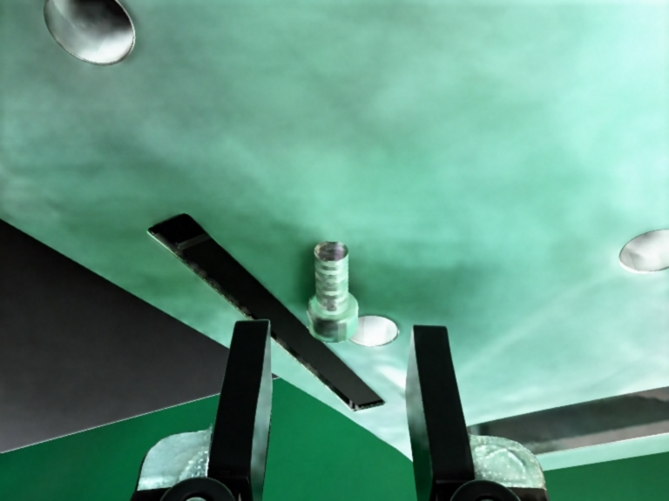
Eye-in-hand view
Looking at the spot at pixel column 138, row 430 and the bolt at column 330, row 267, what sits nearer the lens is the bolt at column 330, row 267.
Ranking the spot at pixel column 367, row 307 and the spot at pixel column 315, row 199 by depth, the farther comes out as the spot at pixel column 367, row 307.
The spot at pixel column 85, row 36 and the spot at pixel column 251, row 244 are 2 in apart.
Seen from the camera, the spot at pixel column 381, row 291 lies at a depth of 6 in.
